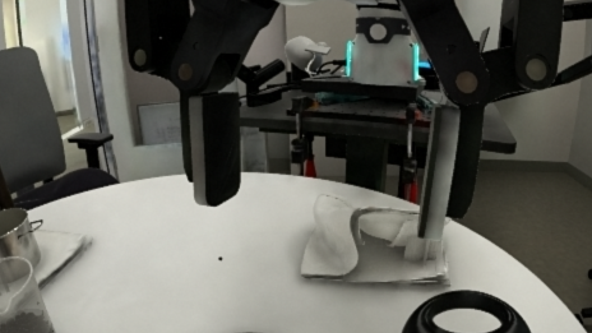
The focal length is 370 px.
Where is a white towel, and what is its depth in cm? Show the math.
Pixel: (341, 255)
Edge pixels: (375, 284), (381, 206)
Size in the image = sqrt((381 - 375)^2 + (284 - 206)^2) = 78 px
Actual size: about 8.2 cm
Depth = focal length * actual size / size in the image = 370 * 8.2 / 78 = 38.9 cm
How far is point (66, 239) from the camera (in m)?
0.452
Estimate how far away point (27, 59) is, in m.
1.190
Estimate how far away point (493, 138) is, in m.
0.561
